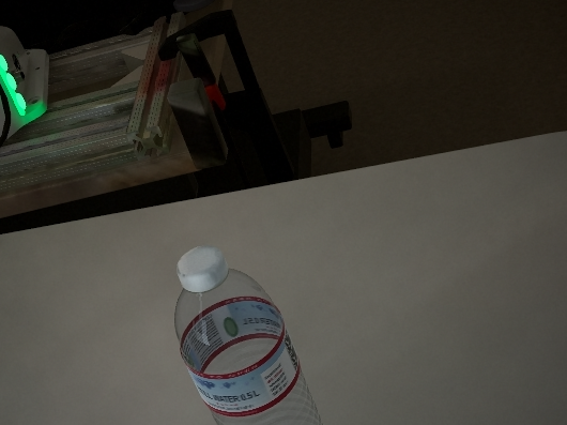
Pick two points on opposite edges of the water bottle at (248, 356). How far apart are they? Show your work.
Physical size: about 6.3 cm
Endpoints: (192, 379), (291, 340)
Size in pixels = sqrt((291 - 192)^2 + (379 - 340)^2) = 106 px
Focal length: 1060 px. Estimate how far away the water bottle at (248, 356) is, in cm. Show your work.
Depth = focal length * physical size / size in pixels = 1060 * 6.3 / 106 = 63.0 cm
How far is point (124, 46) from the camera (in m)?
1.303
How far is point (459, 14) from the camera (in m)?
2.624
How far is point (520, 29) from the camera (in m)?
2.482
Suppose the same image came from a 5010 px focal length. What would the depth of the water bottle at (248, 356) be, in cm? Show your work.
Depth = focal length * physical size / size in pixels = 5010 * 6.3 / 106 = 297.8 cm
